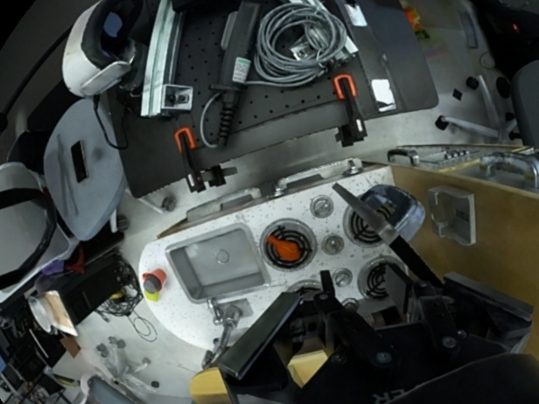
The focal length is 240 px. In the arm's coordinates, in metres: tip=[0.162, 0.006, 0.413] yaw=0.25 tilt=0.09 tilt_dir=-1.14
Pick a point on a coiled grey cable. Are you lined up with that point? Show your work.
Coiled grey cable: pixel (336, 40)
Spot straight below the gripper: (316, 192)
Error right in the image ≈ 0.028 m
Error up in the image ≈ 0.249 m
Image right, in the arm's axes = (cos(yaw), sin(yaw)) = (cos(0.25), sin(0.25)) = (0.969, 0.247)
Image up, in the arm's axes = (-sin(yaw), cos(yaw)) = (-0.247, 0.969)
Move = error right × image right + error up × image up = 0.028 × (0.969, 0.247) + 0.249 × (-0.247, 0.969) = (-0.034, 0.248) m
Target = tip + move = (0.162, 0.006) + (-0.034, 0.248) = (0.128, 0.254) m
Distance to move = √((-0.034)² + 0.248²) = 0.250 m
Lined up (within 0.02 m)? 0.250 ≥ 0.02, so no
